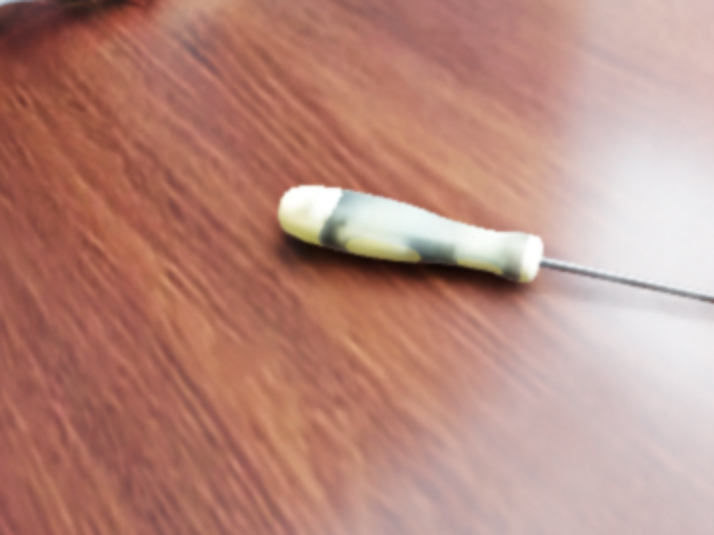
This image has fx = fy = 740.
### I'd like the distance from the camera to point column 378, row 321.
1. 11.6cm
2. 23.9cm
2

### Depth ordering question: point column 449, row 439 in front of point column 289, row 102 relative to the camera?
1. No
2. Yes
2

### Of point column 24, row 201 and point column 702, row 390, which is a longer way from the camera?
1. point column 702, row 390
2. point column 24, row 201
2

### Please verify whether the lens is less than 40cm from point column 180, row 165.
1. No
2. Yes
2

### What's the z-distance of point column 236, row 413 from the camera?
1. 37.0cm
2. 59.9cm
3. 22.8cm
4. 14.1cm
3

### what's the real distance point column 289, row 102 to point column 180, row 165
1. 3.5cm
2. 5.3cm
2

